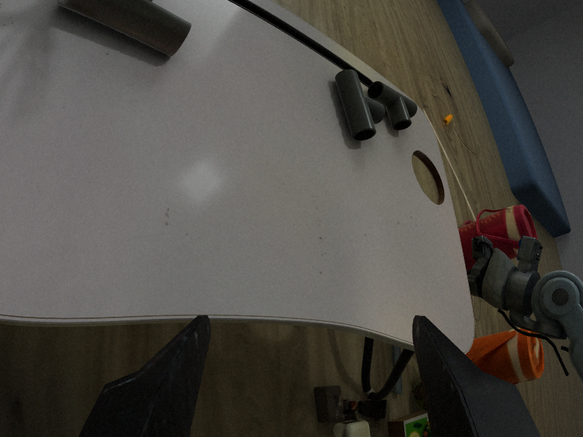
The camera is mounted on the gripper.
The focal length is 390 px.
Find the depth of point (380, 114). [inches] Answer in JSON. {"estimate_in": 17.1}
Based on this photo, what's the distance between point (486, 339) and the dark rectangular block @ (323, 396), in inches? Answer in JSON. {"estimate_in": 17.3}
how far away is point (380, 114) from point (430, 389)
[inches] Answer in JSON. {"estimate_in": 15.7}
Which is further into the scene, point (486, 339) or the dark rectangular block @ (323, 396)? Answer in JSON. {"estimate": "point (486, 339)"}
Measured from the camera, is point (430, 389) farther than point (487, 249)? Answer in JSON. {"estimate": false}
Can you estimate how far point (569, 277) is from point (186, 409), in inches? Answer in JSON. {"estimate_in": 23.4}
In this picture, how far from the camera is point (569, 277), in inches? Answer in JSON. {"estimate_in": 18.7}
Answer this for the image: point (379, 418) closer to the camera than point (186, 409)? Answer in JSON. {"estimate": false}
